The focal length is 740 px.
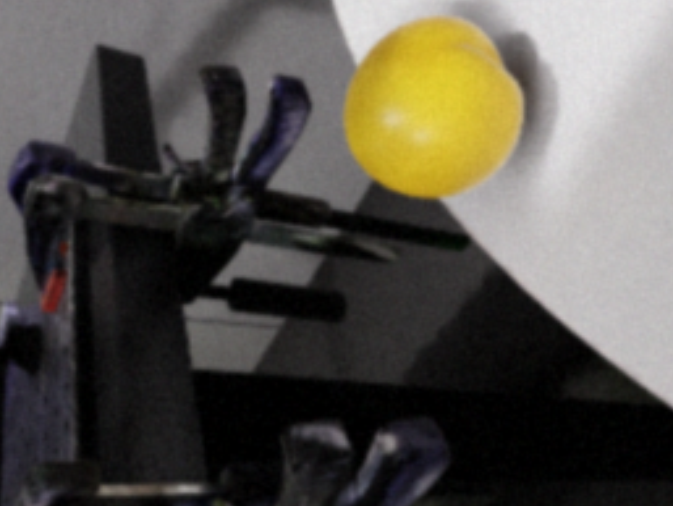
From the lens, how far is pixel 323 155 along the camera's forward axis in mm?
1615

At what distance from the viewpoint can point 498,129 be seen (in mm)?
225

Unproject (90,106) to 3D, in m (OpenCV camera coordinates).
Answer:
(-0.185, -0.110, 0.547)

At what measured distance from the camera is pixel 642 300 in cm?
19.8

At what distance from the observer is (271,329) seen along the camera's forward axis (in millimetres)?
2016

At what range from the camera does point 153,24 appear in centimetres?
128.8

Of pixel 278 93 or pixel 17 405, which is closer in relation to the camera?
pixel 278 93

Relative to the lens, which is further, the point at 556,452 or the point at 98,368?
the point at 556,452

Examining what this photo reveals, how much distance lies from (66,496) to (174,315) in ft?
0.437

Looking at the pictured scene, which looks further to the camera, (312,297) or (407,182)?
(312,297)

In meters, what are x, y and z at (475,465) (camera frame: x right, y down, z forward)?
(0.101, 0.155, 0.541)

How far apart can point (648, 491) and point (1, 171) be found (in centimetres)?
125.7

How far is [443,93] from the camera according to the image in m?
0.221

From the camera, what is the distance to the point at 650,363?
7.62 inches

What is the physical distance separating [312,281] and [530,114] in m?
1.683

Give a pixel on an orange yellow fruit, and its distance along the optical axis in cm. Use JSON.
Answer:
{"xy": [454, 90], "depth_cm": 22.1}

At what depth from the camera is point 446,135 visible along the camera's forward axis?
0.222m

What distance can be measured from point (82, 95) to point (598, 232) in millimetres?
479
